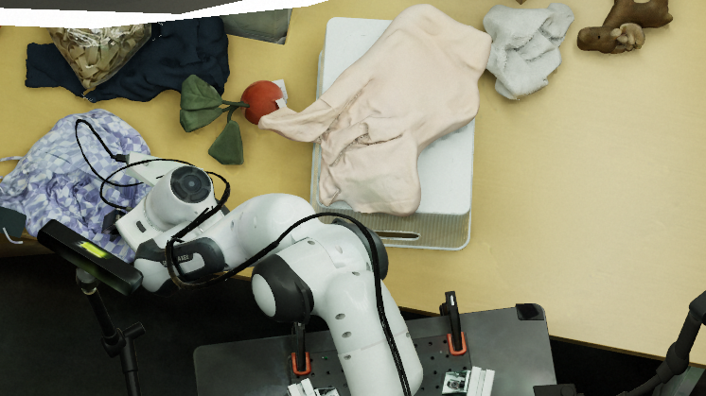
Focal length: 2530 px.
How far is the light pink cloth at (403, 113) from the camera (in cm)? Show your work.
Physical size ~ 38.3 cm
Edges: (319, 178), (490, 49)
Size in pixels = sqrt((490 - 319)**2 + (178 - 49)**2) = 214 px
Depth = focal length * physical size / size in pixels = 2530 * 38.3 / 214 = 452.8 cm
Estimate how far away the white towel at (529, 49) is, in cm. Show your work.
Physical size ~ 15.7 cm
Edges: (528, 8), (531, 94)
Size in pixels = sqrt((531 - 528)**2 + (94 - 8)**2) = 86 px
Depth = focal length * physical size / size in pixels = 2530 * 15.7 / 86 = 461.9 cm
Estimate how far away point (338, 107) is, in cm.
435.0
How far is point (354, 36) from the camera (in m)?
4.483
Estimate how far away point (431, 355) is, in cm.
426.1
